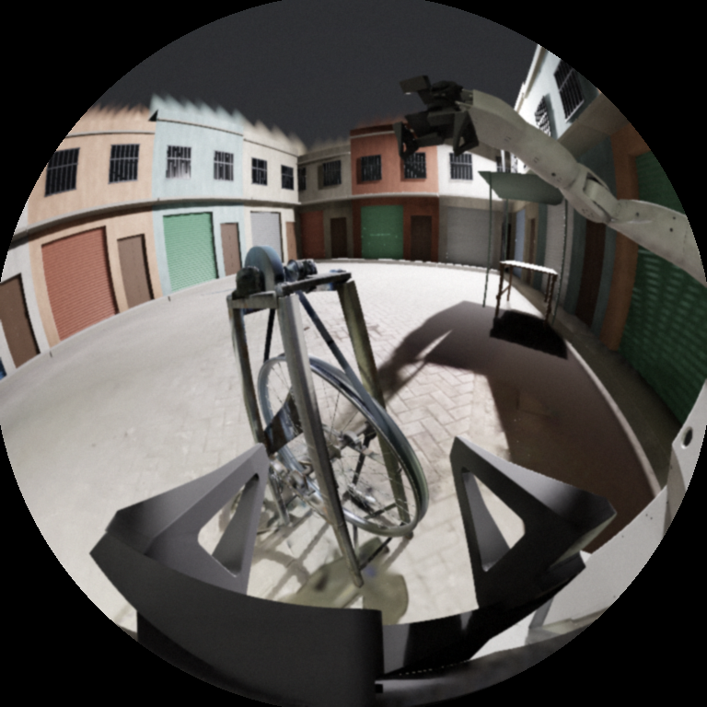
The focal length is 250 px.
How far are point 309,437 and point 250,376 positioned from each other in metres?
0.252

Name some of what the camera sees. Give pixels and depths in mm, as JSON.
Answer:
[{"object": "pedal-powered wheeled machine", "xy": [269, 287], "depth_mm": 399}]

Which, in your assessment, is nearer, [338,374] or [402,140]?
[402,140]

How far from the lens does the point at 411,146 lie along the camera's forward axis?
0.327 metres

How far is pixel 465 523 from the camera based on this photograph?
0.268ft

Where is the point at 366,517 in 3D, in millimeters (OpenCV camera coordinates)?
(46, 560, 719)

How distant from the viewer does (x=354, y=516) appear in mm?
718

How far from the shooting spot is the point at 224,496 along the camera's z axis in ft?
0.218

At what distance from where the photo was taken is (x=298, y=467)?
2.856ft

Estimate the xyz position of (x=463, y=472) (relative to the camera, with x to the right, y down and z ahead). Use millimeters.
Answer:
(48, 52, 93)

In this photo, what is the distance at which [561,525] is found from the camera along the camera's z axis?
0.110 feet

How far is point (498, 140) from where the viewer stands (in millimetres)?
307

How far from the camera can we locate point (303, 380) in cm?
36.8

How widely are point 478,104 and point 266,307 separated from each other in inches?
21.34

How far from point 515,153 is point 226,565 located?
2.264ft

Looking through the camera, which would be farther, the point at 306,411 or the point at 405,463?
the point at 405,463

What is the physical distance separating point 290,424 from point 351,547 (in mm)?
406

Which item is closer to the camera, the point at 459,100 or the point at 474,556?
the point at 474,556
